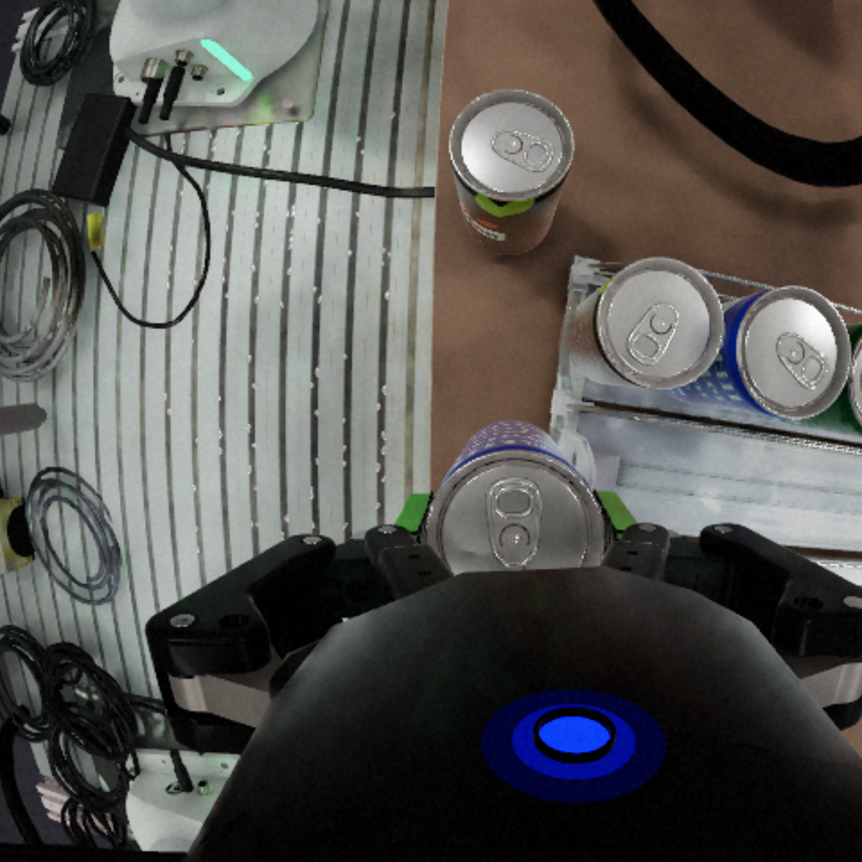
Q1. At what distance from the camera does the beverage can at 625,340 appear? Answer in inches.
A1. 8.8

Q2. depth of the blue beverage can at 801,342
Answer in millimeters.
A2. 207

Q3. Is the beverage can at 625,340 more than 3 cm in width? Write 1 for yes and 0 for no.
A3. 1

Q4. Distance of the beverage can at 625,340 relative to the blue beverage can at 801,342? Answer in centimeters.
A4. 7.1

